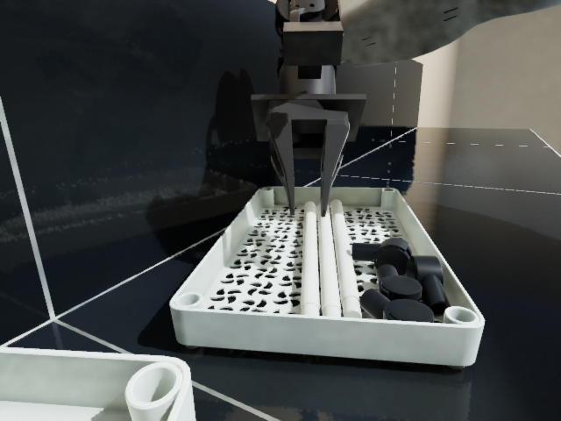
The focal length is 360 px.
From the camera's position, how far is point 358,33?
34.8 cm

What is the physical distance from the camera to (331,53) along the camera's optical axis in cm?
26.1

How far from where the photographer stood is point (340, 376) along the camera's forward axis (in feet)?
0.736

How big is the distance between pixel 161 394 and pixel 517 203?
0.597 metres

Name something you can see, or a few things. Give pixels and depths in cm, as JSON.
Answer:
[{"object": "white perforated tray", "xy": [455, 339], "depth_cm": 21.3}, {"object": "white post", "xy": [308, 288], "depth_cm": 28.0}]

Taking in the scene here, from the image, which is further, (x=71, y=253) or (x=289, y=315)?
(x=71, y=253)

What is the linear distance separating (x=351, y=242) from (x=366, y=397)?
0.210 m

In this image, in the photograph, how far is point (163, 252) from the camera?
0.387 m

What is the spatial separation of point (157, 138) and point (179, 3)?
138 mm

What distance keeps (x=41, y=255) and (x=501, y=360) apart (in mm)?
336

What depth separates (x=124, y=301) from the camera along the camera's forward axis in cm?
31.4

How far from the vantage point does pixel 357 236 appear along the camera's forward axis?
0.420 m

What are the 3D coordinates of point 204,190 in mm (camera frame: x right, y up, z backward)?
(-92, 24, -434)

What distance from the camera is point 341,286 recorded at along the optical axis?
0.289 metres

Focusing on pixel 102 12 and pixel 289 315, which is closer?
pixel 289 315

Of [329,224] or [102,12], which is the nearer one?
[102,12]

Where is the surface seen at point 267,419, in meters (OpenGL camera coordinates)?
(-0.007, -0.114, -0.196)

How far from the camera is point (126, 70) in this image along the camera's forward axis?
0.320 meters
